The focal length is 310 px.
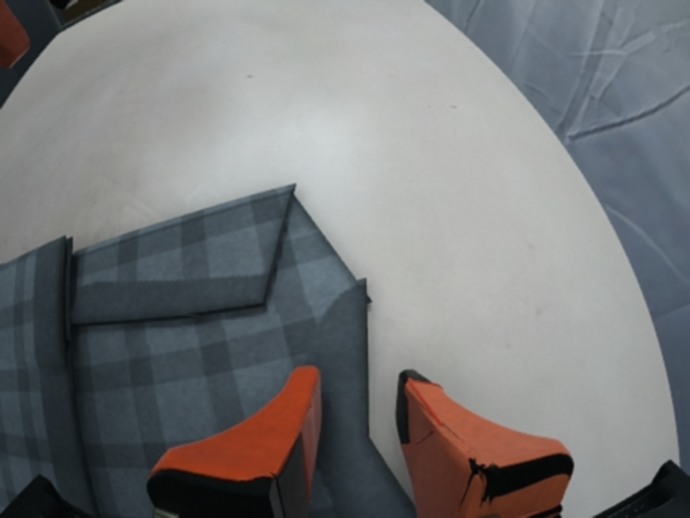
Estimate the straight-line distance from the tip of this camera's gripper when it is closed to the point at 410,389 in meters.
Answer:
0.028

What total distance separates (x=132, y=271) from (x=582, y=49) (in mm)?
456

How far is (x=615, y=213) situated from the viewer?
0.840 feet

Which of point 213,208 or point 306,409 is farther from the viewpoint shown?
point 213,208

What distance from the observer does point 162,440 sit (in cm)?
10.6

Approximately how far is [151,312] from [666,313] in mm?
434

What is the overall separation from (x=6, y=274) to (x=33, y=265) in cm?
3.8

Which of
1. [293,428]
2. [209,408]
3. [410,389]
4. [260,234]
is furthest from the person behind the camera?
[260,234]

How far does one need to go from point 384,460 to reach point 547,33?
458 mm

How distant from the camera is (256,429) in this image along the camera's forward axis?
0.063 metres

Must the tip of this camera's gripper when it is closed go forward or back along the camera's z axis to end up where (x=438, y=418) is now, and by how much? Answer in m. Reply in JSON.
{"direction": "back", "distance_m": 0.042}

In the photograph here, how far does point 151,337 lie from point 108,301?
3.2 cm

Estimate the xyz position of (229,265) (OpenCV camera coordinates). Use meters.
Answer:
(-0.053, 0.003, 0.136)

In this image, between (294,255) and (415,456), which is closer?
(415,456)

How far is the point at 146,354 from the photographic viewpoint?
12.1 cm

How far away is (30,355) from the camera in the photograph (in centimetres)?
10.4

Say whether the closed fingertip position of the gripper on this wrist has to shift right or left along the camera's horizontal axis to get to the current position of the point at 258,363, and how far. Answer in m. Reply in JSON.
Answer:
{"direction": "left", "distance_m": 0.042}

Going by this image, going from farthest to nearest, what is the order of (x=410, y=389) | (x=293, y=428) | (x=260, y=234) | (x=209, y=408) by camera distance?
1. (x=260, y=234)
2. (x=209, y=408)
3. (x=410, y=389)
4. (x=293, y=428)

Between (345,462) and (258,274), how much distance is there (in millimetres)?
89

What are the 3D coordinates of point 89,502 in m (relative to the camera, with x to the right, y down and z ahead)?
(-0.125, 0.119, 0.082)

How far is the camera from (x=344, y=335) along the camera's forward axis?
13.0cm

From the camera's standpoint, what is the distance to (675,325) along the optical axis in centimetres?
18.6

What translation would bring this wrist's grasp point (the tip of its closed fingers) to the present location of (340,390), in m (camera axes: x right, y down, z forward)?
(-0.007, 0.001, 0.011)

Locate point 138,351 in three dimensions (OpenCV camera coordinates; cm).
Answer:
(-9.8, 4.4, 12.1)

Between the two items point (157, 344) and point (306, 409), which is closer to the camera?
point (306, 409)

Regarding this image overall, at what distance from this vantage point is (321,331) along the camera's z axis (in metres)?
0.130

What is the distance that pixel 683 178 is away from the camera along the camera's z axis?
15.8 cm
